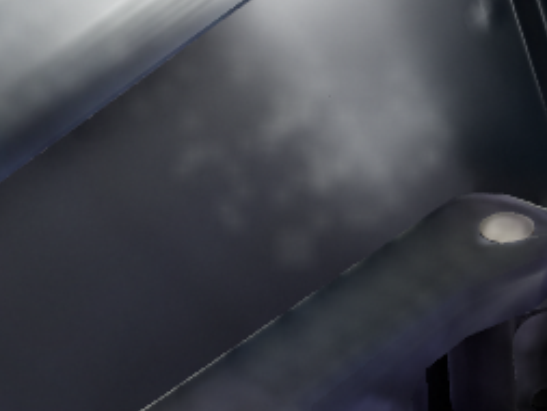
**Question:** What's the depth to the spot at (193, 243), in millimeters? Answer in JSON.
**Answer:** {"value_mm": 172}

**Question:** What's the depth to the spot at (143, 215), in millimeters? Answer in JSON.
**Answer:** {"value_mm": 166}

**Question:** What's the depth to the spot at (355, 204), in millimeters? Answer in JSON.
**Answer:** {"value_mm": 185}

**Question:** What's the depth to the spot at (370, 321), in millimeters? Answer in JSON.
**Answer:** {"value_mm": 112}

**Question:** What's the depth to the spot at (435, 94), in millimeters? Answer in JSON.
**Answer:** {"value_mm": 186}

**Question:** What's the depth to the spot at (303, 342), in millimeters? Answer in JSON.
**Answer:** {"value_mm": 110}

